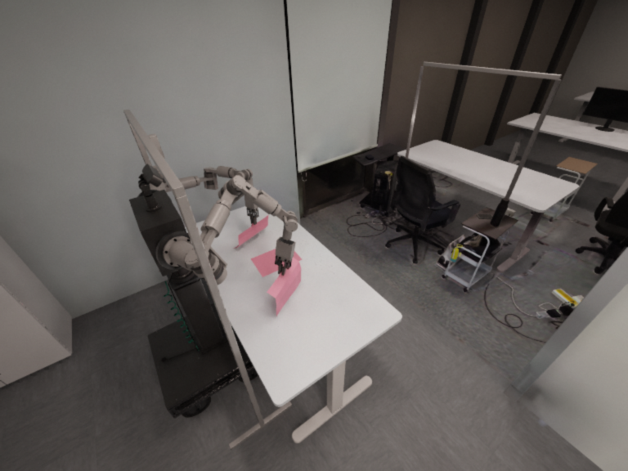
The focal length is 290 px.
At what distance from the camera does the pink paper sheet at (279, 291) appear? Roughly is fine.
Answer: That's 151 cm.
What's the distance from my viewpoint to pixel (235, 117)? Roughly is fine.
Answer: Its depth is about 254 cm.
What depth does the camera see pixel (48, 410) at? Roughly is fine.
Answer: 198 cm or so.
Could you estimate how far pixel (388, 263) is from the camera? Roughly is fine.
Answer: Close to 305 cm.
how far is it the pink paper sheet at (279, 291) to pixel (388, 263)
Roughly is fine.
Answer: Straight line: 182 cm.
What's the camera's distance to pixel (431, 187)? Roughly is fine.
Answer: About 251 cm from the camera.
